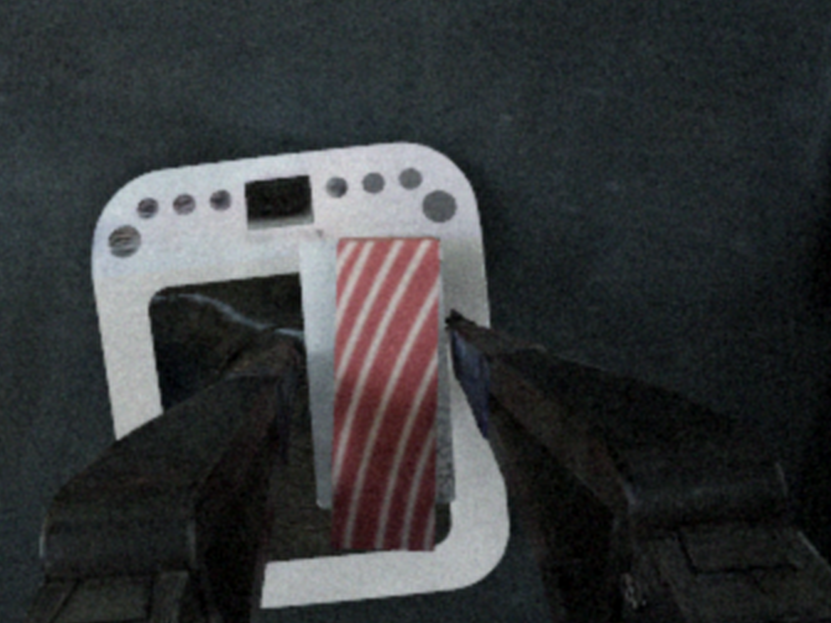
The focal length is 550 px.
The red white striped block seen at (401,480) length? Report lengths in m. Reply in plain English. The object referred to as the red white striped block seen at (401,480) is roughly 0.07m long.
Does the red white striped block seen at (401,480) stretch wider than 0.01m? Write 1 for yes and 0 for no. 1
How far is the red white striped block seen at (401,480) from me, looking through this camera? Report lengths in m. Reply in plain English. The distance from the camera to the red white striped block seen at (401,480) comes out to 0.13m.
